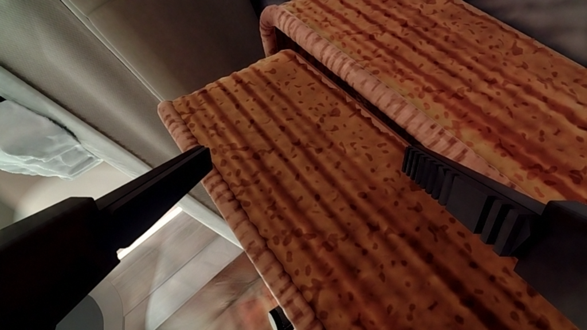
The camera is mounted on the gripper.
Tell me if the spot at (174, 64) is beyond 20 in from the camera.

No

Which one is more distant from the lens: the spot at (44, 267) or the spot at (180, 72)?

The spot at (180, 72)

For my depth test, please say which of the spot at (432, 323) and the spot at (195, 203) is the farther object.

The spot at (195, 203)

